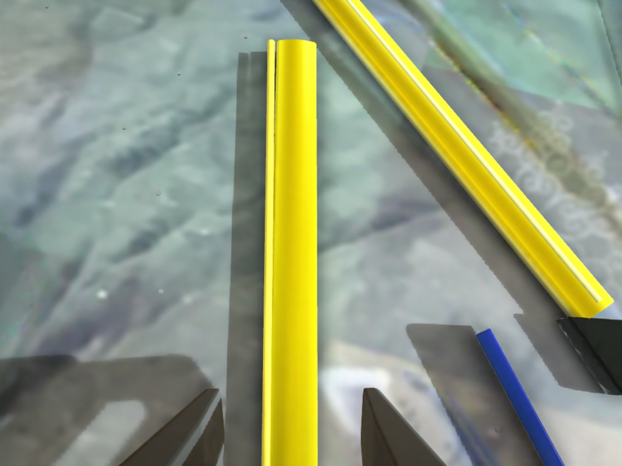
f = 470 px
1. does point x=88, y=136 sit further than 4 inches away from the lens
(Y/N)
Y.
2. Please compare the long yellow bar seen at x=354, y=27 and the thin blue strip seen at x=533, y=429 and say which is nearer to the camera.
The thin blue strip.
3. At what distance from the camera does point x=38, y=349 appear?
5.3 inches.
